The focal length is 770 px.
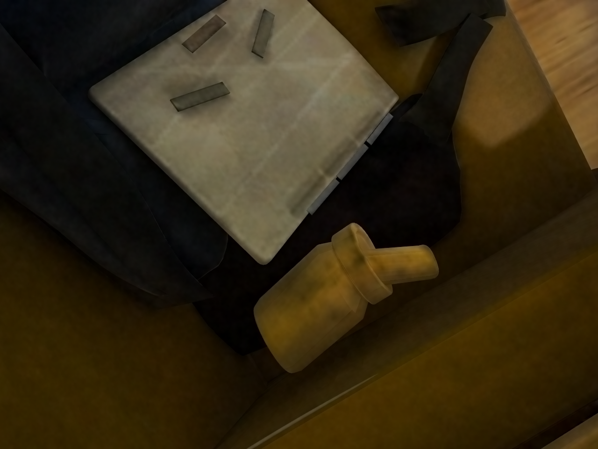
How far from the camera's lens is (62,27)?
1.863ft

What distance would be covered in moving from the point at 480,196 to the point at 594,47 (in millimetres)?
620

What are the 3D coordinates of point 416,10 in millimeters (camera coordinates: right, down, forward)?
(123, -222, 799)

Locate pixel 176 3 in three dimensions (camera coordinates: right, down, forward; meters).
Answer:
(-0.114, -0.206, 0.715)

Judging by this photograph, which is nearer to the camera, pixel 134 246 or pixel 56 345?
pixel 56 345

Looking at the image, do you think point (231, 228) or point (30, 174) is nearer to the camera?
point (30, 174)

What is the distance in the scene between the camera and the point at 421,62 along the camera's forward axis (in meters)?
0.831

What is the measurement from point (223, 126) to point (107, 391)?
0.247 metres

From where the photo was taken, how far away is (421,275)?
685mm

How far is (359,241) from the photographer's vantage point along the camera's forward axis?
0.698m

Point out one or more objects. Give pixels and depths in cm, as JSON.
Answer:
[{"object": "yellowish container", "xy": [339, 286], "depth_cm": 67.2}, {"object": "flat rectangular slab", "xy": [264, 95], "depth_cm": 72.3}]

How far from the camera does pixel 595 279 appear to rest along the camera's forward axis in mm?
602

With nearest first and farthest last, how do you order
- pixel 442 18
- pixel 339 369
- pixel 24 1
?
pixel 24 1, pixel 339 369, pixel 442 18

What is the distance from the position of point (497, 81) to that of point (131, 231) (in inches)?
18.03

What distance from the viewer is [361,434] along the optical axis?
1.939 ft

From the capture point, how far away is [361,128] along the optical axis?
77.3 cm

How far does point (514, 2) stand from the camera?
4.267ft

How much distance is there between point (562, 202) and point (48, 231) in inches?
21.46
